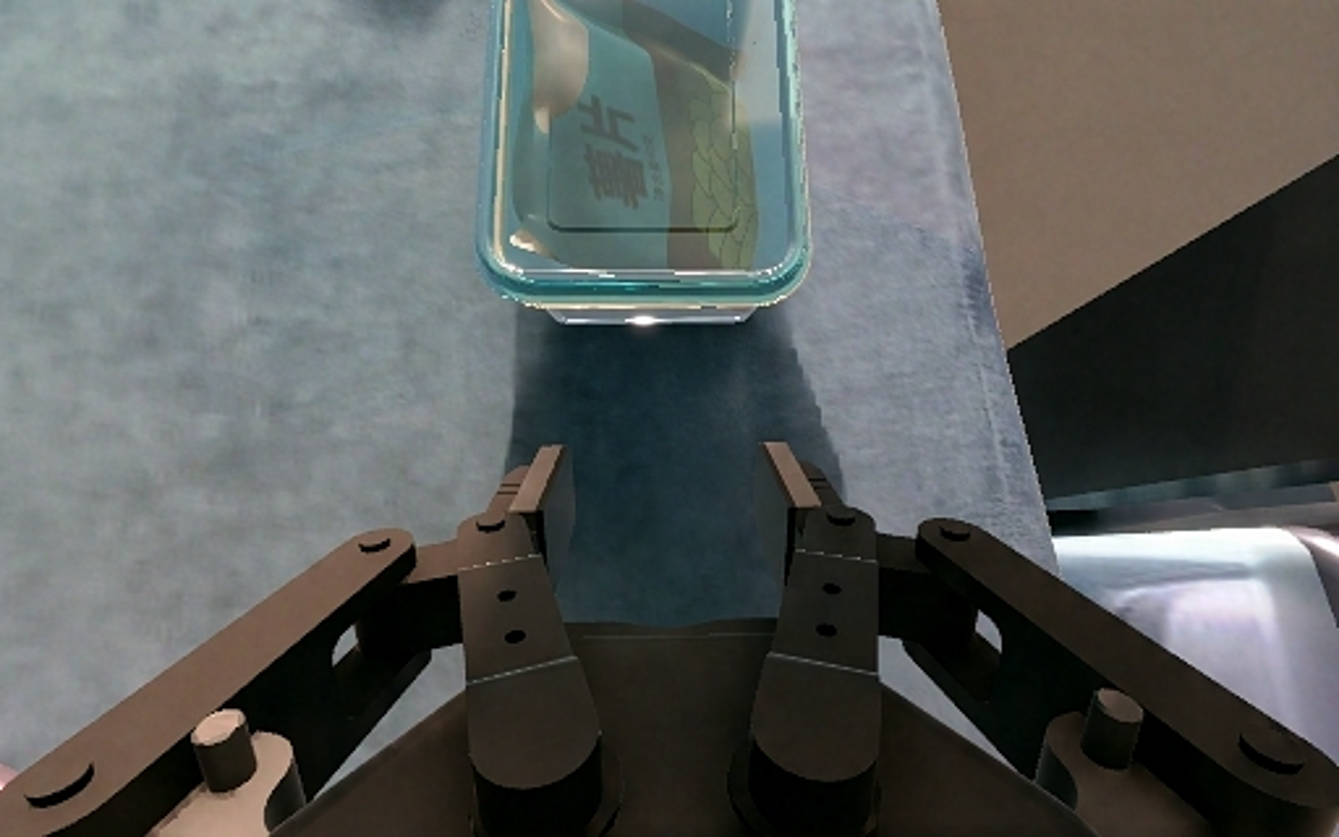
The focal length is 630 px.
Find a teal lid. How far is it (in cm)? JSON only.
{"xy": [660, 163], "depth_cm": 21.3}
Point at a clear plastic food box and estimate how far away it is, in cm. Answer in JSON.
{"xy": [587, 317], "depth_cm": 24.5}
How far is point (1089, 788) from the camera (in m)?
0.070
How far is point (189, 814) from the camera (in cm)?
6.8
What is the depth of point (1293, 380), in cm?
32.3
